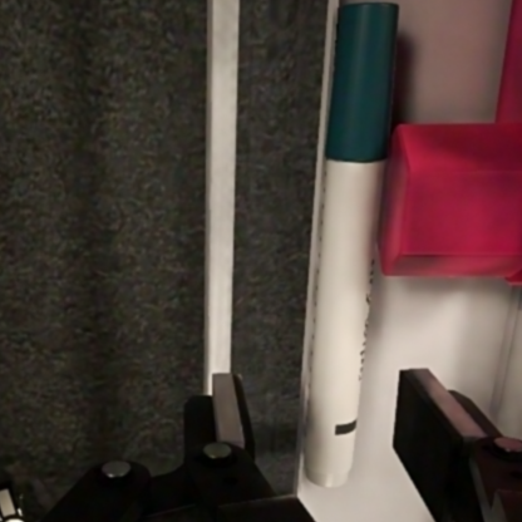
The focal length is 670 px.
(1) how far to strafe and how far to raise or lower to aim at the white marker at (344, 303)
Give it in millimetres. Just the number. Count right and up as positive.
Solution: +11, +20
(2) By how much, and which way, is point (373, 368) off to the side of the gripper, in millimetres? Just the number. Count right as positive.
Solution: +26
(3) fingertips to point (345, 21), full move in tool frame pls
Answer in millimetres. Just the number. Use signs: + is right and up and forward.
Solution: +5, +90, +26
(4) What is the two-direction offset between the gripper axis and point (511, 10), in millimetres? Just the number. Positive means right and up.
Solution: +54, +95
